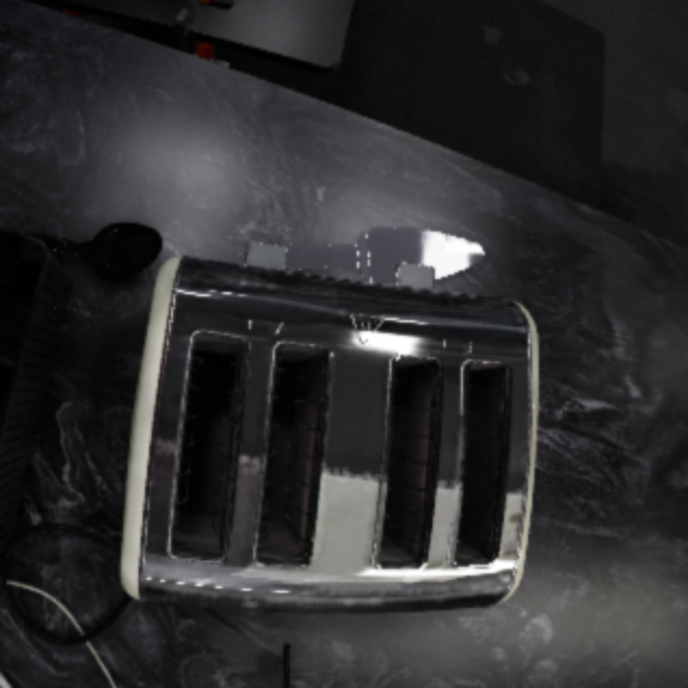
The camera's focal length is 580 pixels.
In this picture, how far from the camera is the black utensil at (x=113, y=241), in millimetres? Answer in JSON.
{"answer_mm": 489}

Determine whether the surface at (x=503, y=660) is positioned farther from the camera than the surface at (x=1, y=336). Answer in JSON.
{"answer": true}

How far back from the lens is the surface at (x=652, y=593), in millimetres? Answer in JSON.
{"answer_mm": 594}

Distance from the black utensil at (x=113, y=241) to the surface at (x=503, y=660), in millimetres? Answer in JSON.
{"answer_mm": 570}

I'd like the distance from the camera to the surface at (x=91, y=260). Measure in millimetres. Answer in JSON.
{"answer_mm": 475}

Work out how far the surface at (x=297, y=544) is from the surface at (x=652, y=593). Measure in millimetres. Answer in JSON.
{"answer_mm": 474}

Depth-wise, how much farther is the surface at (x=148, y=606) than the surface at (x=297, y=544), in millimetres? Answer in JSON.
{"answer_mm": 83}

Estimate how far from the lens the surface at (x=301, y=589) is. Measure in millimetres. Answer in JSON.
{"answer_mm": 342}

